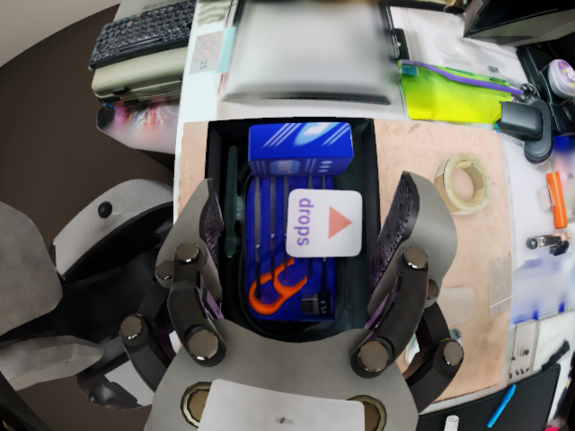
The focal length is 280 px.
The banknote at (208, 60) sits on which side of the fingers, left or right?
[a] left [b] right
[a]
For alignment with the small blue box at (333, 153), is a left correction of the hand required?
[a] Yes [b] No
[b]
Please report the left/right offset of the dark grey-green screwdriver at (236, 218) from the gripper.
[a] 5 cm to the right [b] 5 cm to the left
[b]
How far does the arm still need to advance before the fingertips are even with the small blue box at (333, 153)?
[a] 3 cm [b] 4 cm [c] 2 cm [d] 7 cm
[b]
Estimate depth: the banknote at (208, 60).
[a] 39 cm [b] 20 cm [c] 28 cm
[c]
